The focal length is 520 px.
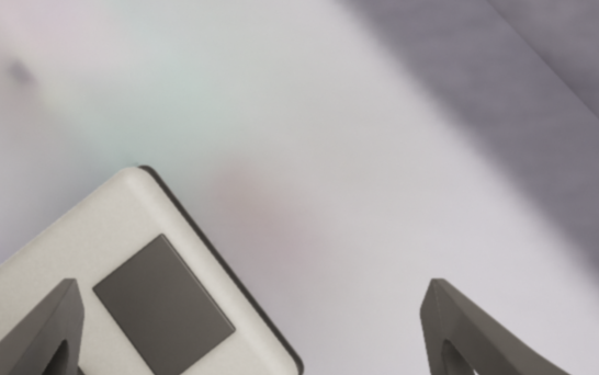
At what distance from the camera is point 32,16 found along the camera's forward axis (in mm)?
1061

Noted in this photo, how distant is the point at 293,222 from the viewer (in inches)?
41.23

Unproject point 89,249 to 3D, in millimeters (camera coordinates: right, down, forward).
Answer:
(-352, 103, 816)

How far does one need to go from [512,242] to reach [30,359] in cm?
108.3

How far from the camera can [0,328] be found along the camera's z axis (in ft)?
2.589

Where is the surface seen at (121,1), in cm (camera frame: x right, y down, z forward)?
(-38.7, -39.9, 107.9)

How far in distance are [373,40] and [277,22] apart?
0.202 metres

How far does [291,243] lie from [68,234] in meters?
0.431

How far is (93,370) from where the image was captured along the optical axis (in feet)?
2.602

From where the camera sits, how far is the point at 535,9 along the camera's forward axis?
113.6 centimetres

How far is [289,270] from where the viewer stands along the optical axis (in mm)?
1035

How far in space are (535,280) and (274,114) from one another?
601 mm

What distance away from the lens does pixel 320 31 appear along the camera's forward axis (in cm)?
110.0

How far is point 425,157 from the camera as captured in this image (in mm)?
1082

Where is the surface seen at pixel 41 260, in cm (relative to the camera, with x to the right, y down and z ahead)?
(-43.4, 12.2, 80.8)

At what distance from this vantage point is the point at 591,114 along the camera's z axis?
1.115 meters
